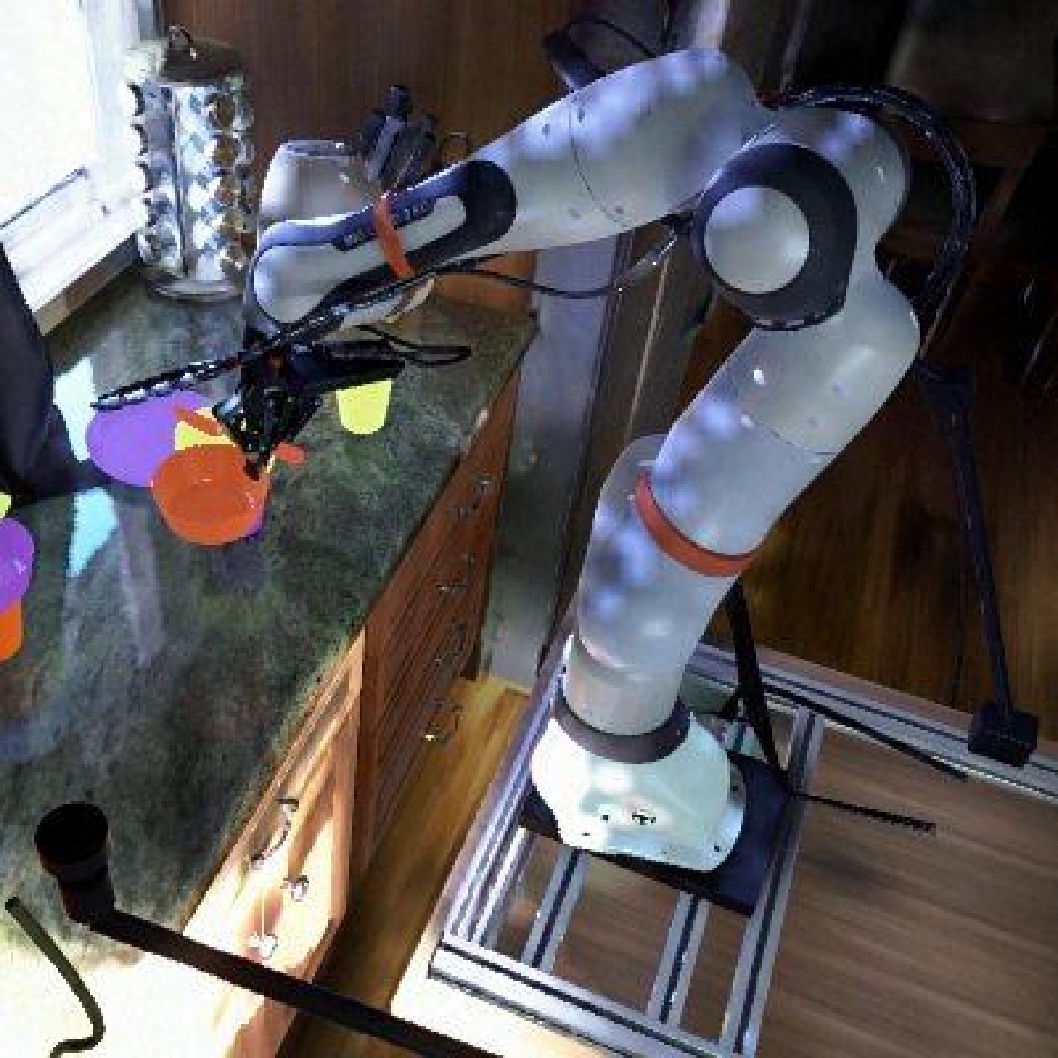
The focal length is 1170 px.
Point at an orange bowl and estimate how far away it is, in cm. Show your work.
Location: (202, 514)
Opposite edges: (153, 494), (267, 494)
Apparent size = 267 - 153 = 114 px
True size ≈ 11.7 cm
Depth = focal length × true size / apparent size = 1170 × 11.7 / 114 = 120.1 cm
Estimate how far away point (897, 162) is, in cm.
82.1
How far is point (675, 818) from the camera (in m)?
1.16
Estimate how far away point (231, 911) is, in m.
1.25
